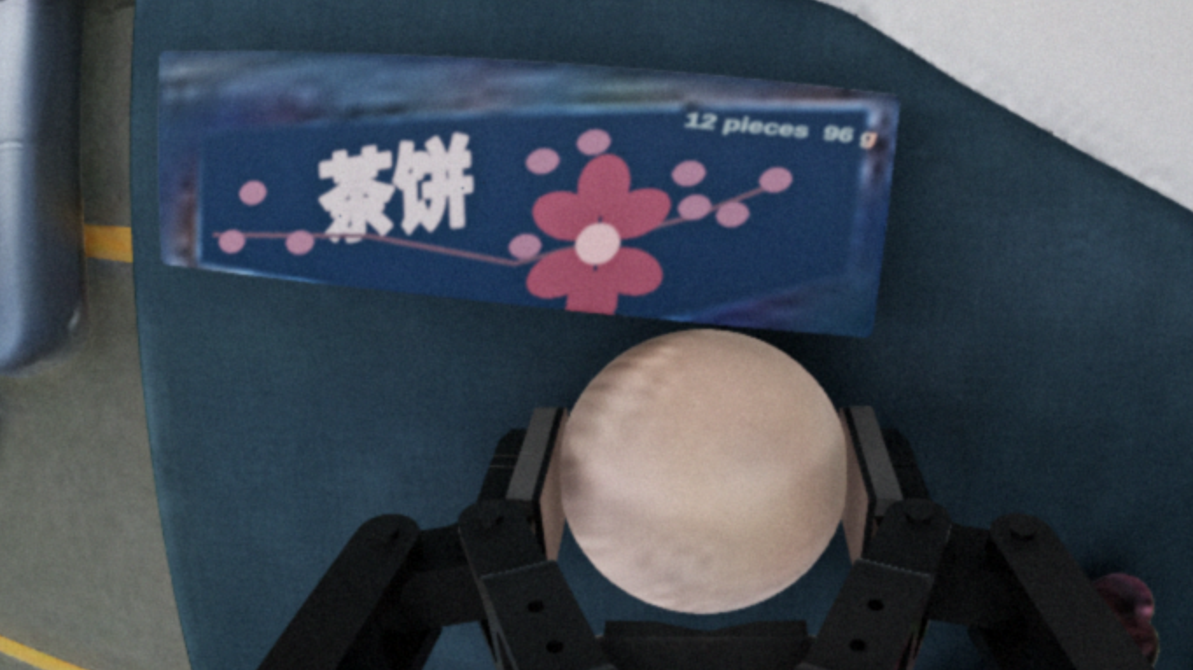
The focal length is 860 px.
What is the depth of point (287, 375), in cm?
20.7
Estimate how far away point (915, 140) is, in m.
0.197
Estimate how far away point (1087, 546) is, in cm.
21.8
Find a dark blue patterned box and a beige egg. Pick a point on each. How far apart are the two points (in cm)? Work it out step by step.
Dark blue patterned box: at (599, 223), depth ≈ 16.5 cm
Beige egg: at (744, 466), depth ≈ 15.8 cm
Gap in the image plane ≈ 5.4 cm
Depth gap = 16.5 − 15.8 = 0.7 cm
Straight-line distance = √(gap in the image plane² + depth gap²) = √(5.4² + 0.7²) = 5.4 cm
